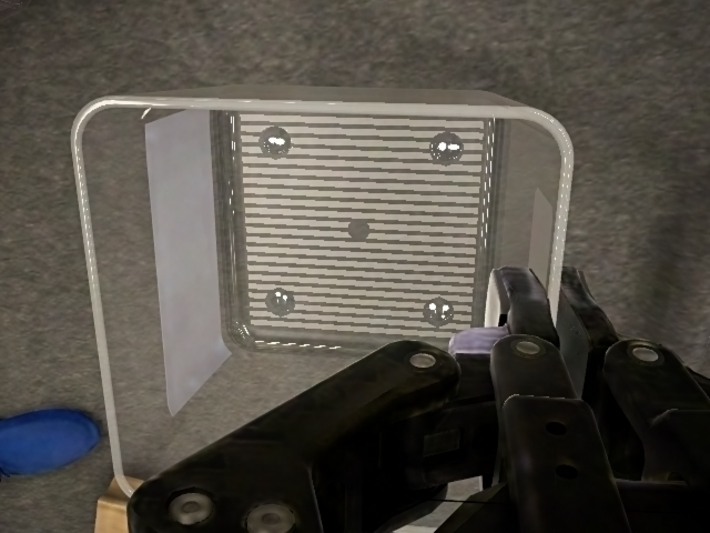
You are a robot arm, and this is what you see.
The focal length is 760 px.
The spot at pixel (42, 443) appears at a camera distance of 0.324 m.
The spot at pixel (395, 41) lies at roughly 0.254 m from the camera.
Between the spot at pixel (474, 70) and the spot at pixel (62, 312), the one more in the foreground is the spot at pixel (474, 70).
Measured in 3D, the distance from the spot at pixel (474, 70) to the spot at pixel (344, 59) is 0.044 m.
